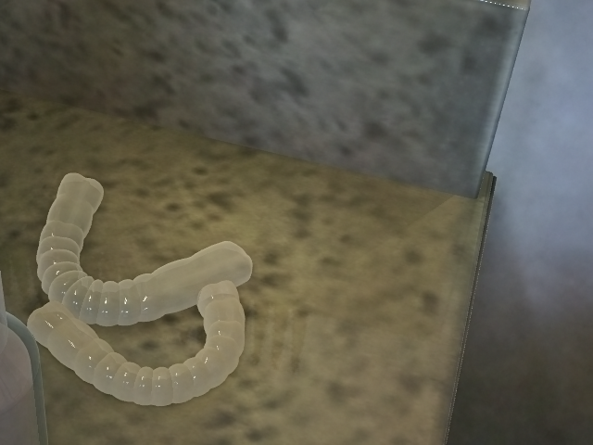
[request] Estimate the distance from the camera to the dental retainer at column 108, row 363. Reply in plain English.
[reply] The depth is 33.9 cm.
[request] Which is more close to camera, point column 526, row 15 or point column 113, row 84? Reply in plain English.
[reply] Point column 526, row 15 is the nearer one.
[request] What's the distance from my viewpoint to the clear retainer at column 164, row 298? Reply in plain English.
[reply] About 35.8 cm.
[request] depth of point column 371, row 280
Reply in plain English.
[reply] Roughly 38.2 cm.
